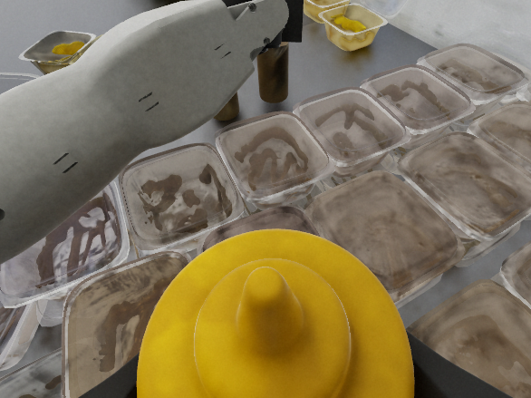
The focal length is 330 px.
the clear plastic container near (368,130) fingertip range	13.8 inches
